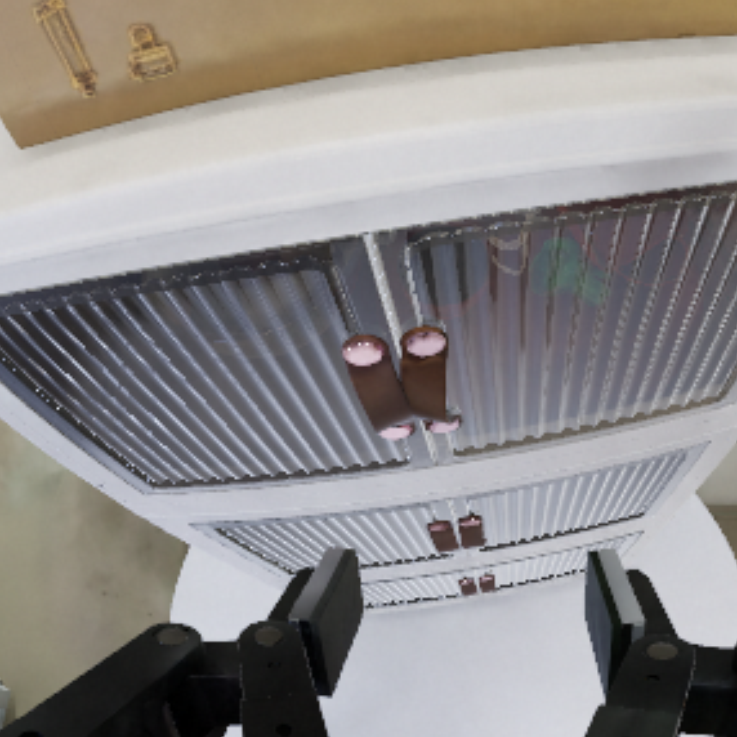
Compared with the surface at (372,119), is the surface at (526,722) farther from the camera? (Y/N)
Y

Compared with the surface at (127,526), is the surface at (496,155) farther from the camera? (Y/N)
N

Compared with the surface at (222,210), is the surface at (320,593) farther from the camera? (Y/N)
N

For this image, determine the depth of the surface at (119,586). Give it in millimeters.
approx. 1711 millimeters

